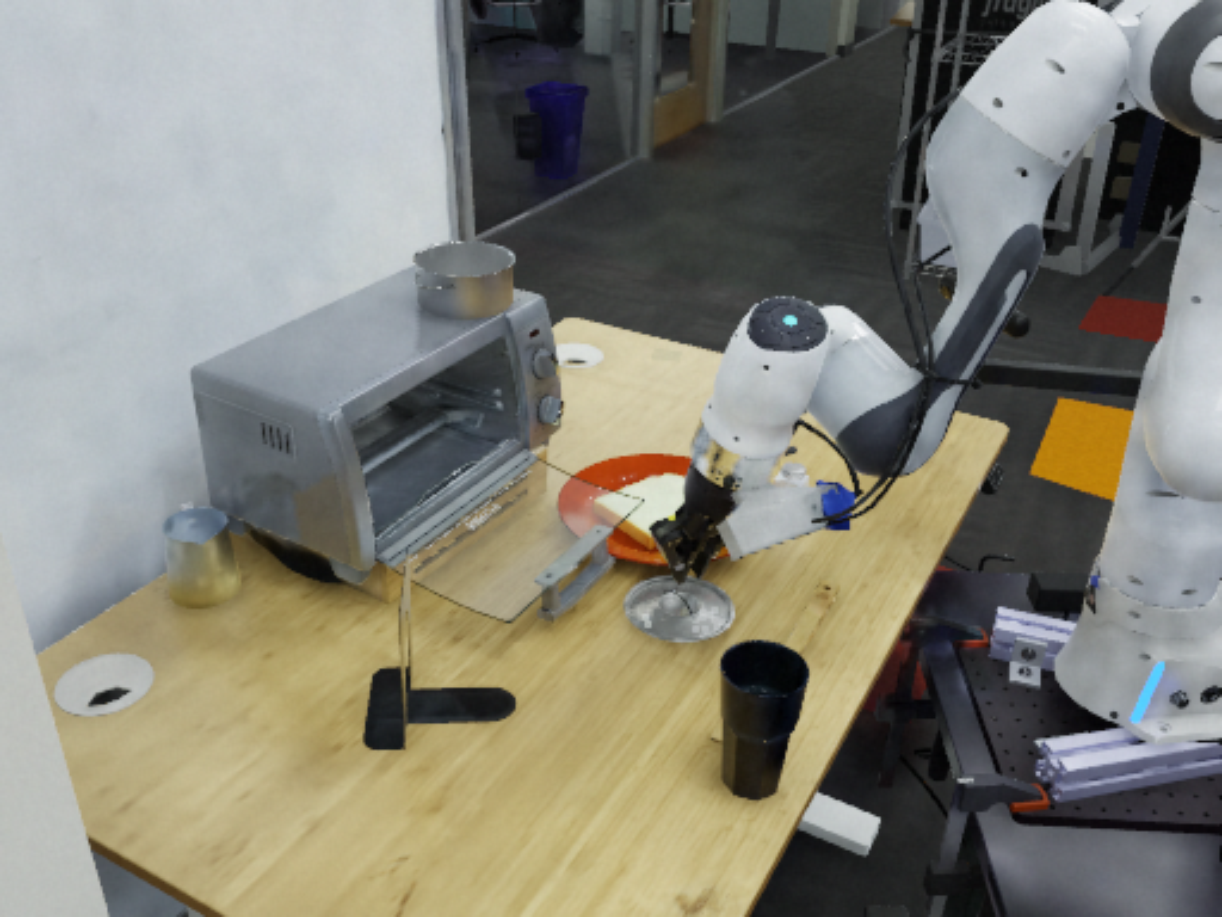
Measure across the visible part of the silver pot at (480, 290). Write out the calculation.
Physical size: about 11.6 cm
Edges: (413, 280), (513, 280)
Size in pixels = 513 - 413 = 100 px
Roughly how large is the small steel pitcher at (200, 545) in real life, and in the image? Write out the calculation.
Physical size: about 11.0 cm
Edges: (198, 509), (206, 608)
Size in pixels = sqrt((206 - 198)^2 + (608 - 509)^2) = 99 px
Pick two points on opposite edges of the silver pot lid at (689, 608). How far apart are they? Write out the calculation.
Physical size: about 12.3 cm
Edges: (623, 608), (734, 608)
Size in pixels = 734 - 623 = 111 px
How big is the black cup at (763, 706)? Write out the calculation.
Physical size: about 14.1 cm
Edges: (763, 639), (763, 797)
Size in pixels = 797 - 639 = 158 px
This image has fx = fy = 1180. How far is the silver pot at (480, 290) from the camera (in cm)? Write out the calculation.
Distance from the camera = focal length * physical size / size in pixels = 1180 * 11.6 / 100 = 136.9 cm
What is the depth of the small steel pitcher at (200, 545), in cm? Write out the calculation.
Distance from the camera = focal length * physical size / size in pixels = 1180 * 11.0 / 99 = 131.1 cm
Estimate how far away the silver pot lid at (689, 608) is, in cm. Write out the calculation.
Distance from the camera = focal length * physical size / size in pixels = 1180 * 12.3 / 111 = 130.8 cm
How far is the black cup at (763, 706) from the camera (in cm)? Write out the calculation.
Distance from the camera = focal length * physical size / size in pixels = 1180 * 14.1 / 158 = 105.3 cm
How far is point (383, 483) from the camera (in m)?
1.383
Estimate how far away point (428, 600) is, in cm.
130.2
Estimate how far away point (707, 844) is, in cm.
101.2
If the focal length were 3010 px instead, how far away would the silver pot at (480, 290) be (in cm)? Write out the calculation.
Distance from the camera = focal length * physical size / size in pixels = 3010 * 11.6 / 100 = 349.2 cm
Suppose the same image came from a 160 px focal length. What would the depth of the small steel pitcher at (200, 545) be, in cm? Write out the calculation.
Distance from the camera = focal length * physical size / size in pixels = 160 * 11.0 / 99 = 17.8 cm
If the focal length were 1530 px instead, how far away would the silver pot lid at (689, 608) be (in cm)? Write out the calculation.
Distance from the camera = focal length * physical size / size in pixels = 1530 * 12.3 / 111 = 169.5 cm
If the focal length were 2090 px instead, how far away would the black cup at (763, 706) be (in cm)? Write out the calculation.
Distance from the camera = focal length * physical size / size in pixels = 2090 * 14.1 / 158 = 186.5 cm
